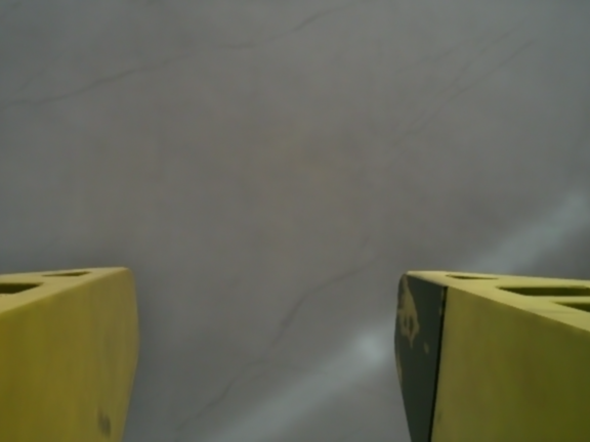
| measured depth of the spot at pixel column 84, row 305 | 6.4 cm. |
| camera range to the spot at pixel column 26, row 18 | 11.0 cm. |
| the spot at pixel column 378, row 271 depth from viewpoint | 13.0 cm. |
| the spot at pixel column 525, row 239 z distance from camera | 13.4 cm. |
